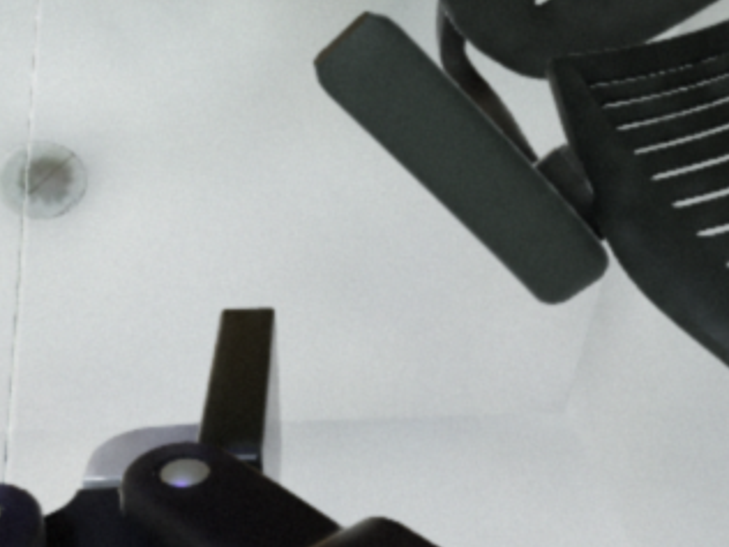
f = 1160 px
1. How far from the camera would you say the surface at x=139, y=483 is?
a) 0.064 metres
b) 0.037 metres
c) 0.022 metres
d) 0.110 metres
d)
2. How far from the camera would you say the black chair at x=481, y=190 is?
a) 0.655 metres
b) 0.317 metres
a)
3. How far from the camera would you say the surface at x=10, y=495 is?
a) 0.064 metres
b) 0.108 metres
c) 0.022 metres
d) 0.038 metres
b)
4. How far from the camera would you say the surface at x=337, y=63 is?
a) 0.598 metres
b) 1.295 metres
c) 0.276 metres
a)
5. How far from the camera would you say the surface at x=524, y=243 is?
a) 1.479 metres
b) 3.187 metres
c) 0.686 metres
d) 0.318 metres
c)
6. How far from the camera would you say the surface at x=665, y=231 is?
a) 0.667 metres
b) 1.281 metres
a)
